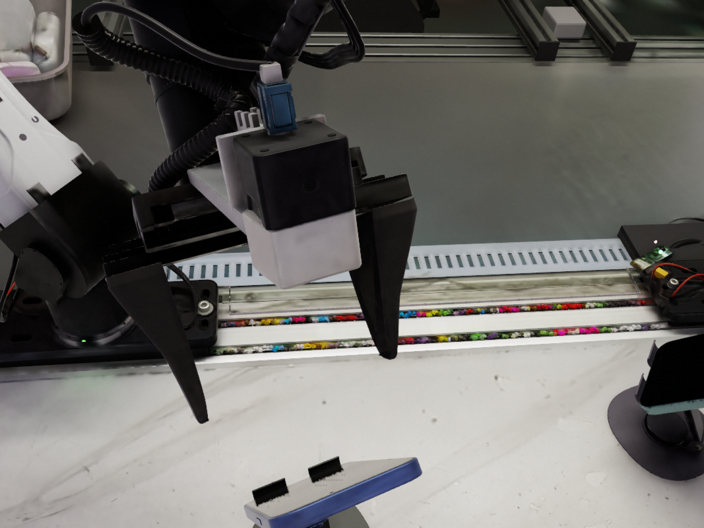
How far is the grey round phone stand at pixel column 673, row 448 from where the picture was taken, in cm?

50.0

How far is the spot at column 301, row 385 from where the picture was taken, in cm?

52.6

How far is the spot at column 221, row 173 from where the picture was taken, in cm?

25.5

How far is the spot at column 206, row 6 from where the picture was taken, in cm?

27.6

